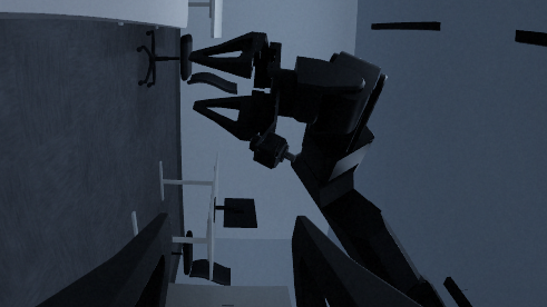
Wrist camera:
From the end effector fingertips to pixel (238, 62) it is 22.8 cm.
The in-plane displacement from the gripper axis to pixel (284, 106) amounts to 5.8 cm to the right and 5.5 cm down.
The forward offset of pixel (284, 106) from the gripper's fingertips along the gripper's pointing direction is 24.1 cm.
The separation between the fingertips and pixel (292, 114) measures 25.2 cm.
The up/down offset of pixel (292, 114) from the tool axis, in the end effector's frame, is 6.2 cm down.
